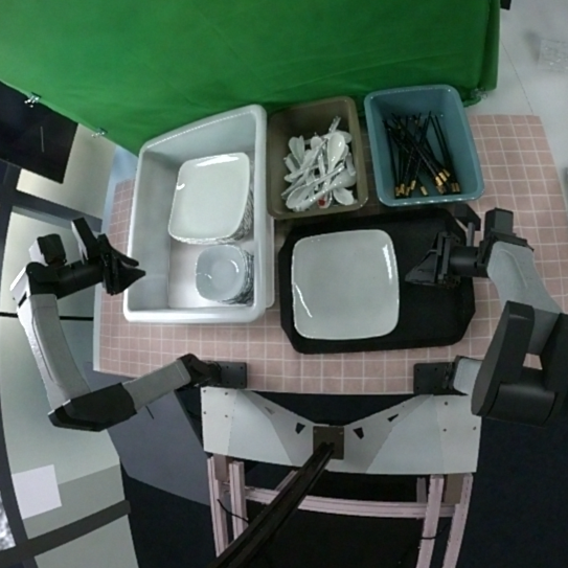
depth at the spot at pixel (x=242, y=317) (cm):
65.8
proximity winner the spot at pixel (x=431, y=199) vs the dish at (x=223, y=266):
spot at pixel (x=431, y=199)
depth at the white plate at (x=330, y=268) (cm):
74.6
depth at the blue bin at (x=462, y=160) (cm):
62.8
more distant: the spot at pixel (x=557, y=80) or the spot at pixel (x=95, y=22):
spot at pixel (x=557, y=80)
